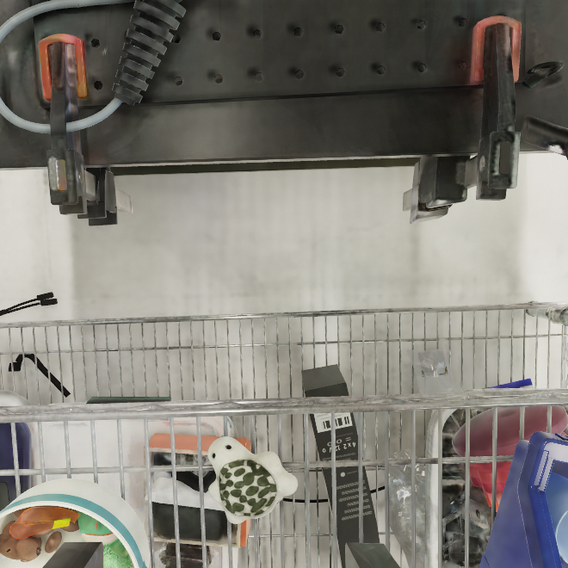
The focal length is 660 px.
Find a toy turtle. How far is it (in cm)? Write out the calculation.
Position in the image: (241, 469)
Edges: (214, 440), (271, 511)
Span in the image = √((271 − 214)² + (511 − 440)²) = 91 px
True span ≈ 6.5 cm
Depth = focal length × true span / span in the image = 660 × 6.5 / 91 = 47.1 cm
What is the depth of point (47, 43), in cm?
40.3
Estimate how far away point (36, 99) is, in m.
0.43
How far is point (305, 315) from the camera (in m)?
1.07
